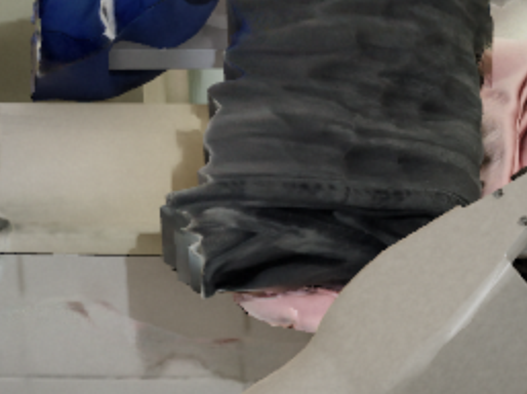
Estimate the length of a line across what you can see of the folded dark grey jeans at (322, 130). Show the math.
Real span ≈ 20.0 cm
Edge pixels: (205, 130), (481, 130)
Apparent span = 481 - 205 = 276 px
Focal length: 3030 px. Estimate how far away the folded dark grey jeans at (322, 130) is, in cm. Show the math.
Distance from the camera = focal length × real span / apparent span = 3030 × 20.0 / 276 = 219.6 cm
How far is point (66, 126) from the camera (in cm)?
232.7
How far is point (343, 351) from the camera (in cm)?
179.4
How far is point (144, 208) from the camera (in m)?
2.254
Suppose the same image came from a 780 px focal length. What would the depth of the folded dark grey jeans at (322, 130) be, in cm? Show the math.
Distance from the camera = focal length × real span / apparent span = 780 × 20.0 / 276 = 56.5 cm
